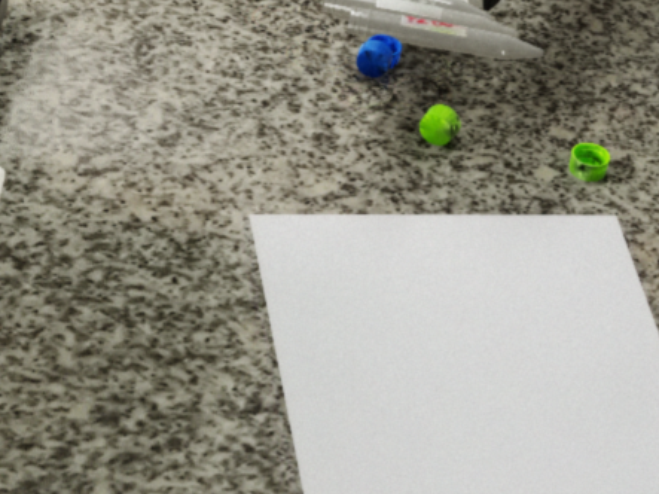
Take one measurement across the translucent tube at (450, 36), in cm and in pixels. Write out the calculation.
Physical size ~ 12.0 cm
Edges: (348, 19), (544, 52)
Size in pixels = sqrt((544 - 348)**2 + (52 - 19)**2) = 199 px
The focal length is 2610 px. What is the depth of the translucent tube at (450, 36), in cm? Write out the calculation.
Distance from the camera = focal length * physical size / size in pixels = 2610 * 12.0 / 199 = 157.4 cm
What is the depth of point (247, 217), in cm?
142.3
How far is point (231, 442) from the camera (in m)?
1.28
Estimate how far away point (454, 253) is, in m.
1.42
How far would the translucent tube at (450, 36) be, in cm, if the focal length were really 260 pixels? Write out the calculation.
Distance from the camera = focal length * physical size / size in pixels = 260 * 12.0 / 199 = 15.7 cm
